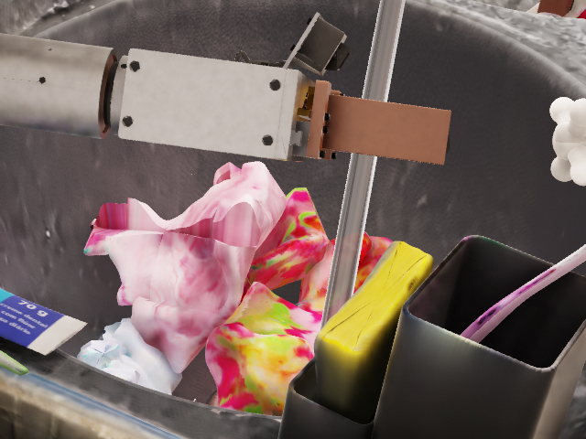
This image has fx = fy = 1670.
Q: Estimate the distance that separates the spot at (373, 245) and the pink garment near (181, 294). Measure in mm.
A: Roughly 148 mm
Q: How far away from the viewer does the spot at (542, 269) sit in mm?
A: Roughly 775 mm
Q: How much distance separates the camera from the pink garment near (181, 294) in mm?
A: Roughly 1110 mm
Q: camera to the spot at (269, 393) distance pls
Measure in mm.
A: Roughly 1074 mm
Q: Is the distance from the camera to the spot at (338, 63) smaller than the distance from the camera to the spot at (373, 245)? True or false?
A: True
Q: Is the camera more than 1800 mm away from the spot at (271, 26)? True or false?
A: False
